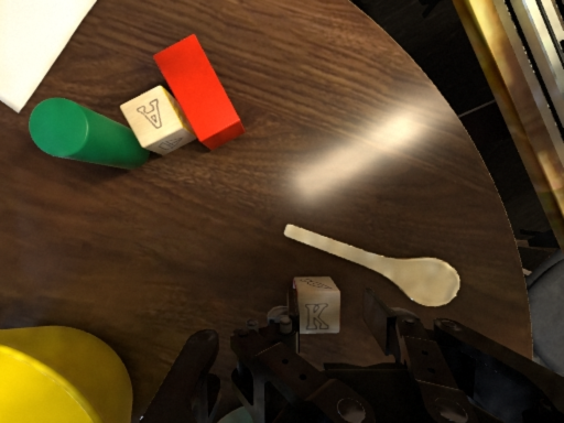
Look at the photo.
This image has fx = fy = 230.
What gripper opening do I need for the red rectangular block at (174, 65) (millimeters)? 29
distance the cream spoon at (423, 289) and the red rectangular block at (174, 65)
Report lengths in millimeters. 242
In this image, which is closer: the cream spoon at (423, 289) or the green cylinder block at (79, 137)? green cylinder block
